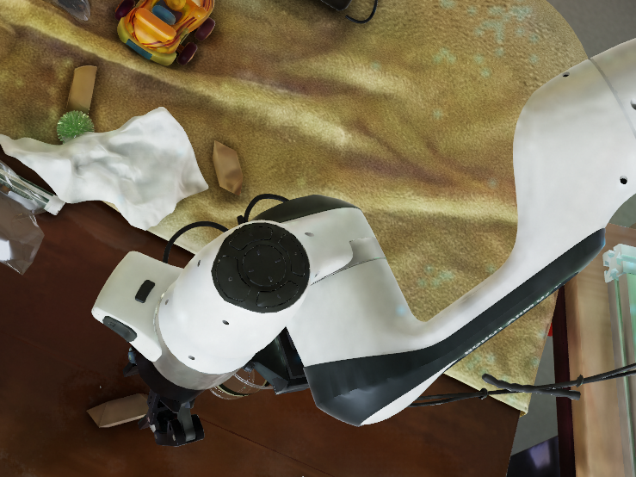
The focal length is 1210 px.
- depth of the white tissue located at (x=139, y=162)
Answer in a sentence.
- Its depth is about 128 centimetres.
- Depth to the curved tan strip located at (x=80, y=75), please. Answer in a sentence.
- I'd say 131 centimetres.
- Check whether the point at (x=197, y=199) lies at a greater depth than the point at (x=373, y=237). (Y/N)
- Y
- The point at (x=597, y=244) — depth? Tell me briefly.
- Around 92 centimetres.
- how much behind the point at (x=302, y=208) is the point at (x=116, y=445)
Tell me briefly.
- Looks like 25 centimetres.
- So is the point at (x=222, y=26) further from the camera than 300 centimetres, would you say? (Y/N)
- N
